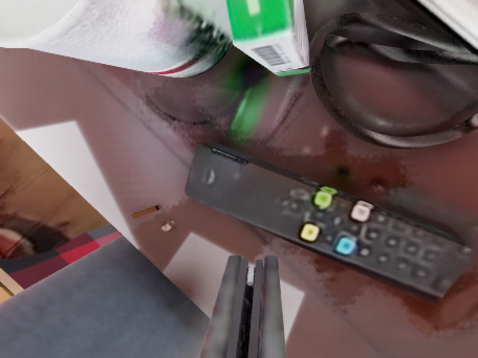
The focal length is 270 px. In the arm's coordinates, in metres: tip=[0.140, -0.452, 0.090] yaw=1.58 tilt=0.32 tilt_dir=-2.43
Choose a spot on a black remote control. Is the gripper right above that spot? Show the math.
Black remote control: pixel (343, 232)
Spot straight below the gripper: (292, 206)
Offset right in the picture: about 0.031 m
Offset up in the picture: about -0.015 m
Picture right, in the arm's axes = (cos(yaw), sin(yaw)) = (cos(1.58), sin(1.58)) = (-0.009, 1.000)
Picture up, in the arm's axes = (-sin(yaw), cos(yaw)) = (-1.000, -0.009)
Move = offset right * picture right + offset up * picture up = 0.031 * (-0.009, 1.000) + (-0.015) * (-1.000, -0.009) = (0.015, 0.031) m
Goal = tip + move = (0.140, -0.452) + (0.015, 0.031) = (0.155, -0.421) m
Distance to move = sqrt(0.015^2 + 0.031^2) = 0.034 m
Lined up (within 0.02 m)? 0.034 >= 0.02, so no
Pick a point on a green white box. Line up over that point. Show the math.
Green white box: pixel (281, 39)
Spot straight below the gripper: (292, 206)
Offset right in the picture: about 0.005 m (measured in the arm's xy plane; from this camera angle, the point appears left of the landing spot)
Offset up in the picture: about 0.079 m
Picture right, in the arm's axes = (cos(yaw), sin(yaw)) = (cos(1.58), sin(1.58)) = (-0.009, 1.000)
Picture up, in the arm's axes = (-sin(yaw), cos(yaw)) = (-1.000, -0.009)
Move = offset right * picture right + offset up * picture up = 0.005 * (-0.009, 1.000) + 0.079 * (-1.000, -0.009) = (-0.079, 0.004) m
Goal = tip + move = (0.140, -0.452) + (-0.079, 0.004) = (0.061, -0.448) m
Distance to move = sqrt((-0.079)^2 + 0.004^2) = 0.079 m
Lined up to begin with (within 0.02 m)? 0.079 >= 0.02, so no
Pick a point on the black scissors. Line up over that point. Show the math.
Black scissors: pixel (405, 28)
Spot straight below the gripper: (292, 206)
Offset right in the picture: about 0.055 m
Offset up in the picture: about 0.095 m
Picture right, in the arm's axes = (cos(yaw), sin(yaw)) = (cos(1.58), sin(1.58)) = (-0.009, 1.000)
Picture up, in the arm's axes = (-sin(yaw), cos(yaw)) = (-1.000, -0.009)
Move = offset right * picture right + offset up * picture up = 0.055 * (-0.009, 1.000) + 0.095 * (-1.000, -0.009) = (-0.095, 0.054) m
Goal = tip + move = (0.140, -0.452) + (-0.095, 0.054) = (0.045, -0.398) m
Distance to move = sqrt((-0.095)^2 + 0.054^2) = 0.109 m
Lined up to begin with (within 0.02 m)? 0.109 >= 0.02, so no
